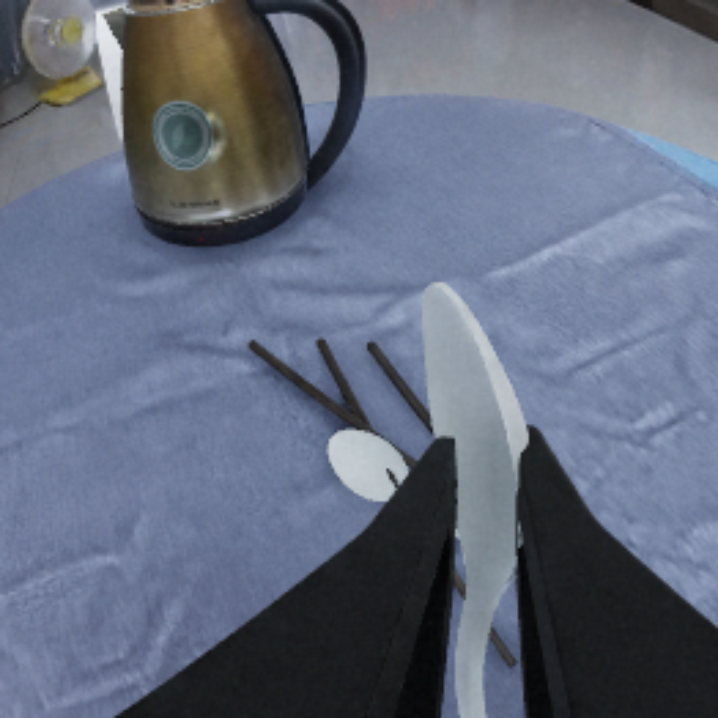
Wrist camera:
In this photo, of the white spoon @ x=483, y=393 and pixel x=187, y=445, the one closer to the camera is the white spoon @ x=483, y=393.
The extra depth of pixel x=327, y=371 over pixel x=193, y=642 is 12.3 cm.
Out of the gold electric kettle @ x=179, y=130 and pixel x=6, y=653, the one further from the camera is the gold electric kettle @ x=179, y=130.
Weighing pixel x=184, y=283 against pixel x=217, y=587 for camera distance, the nearer is pixel x=217, y=587.
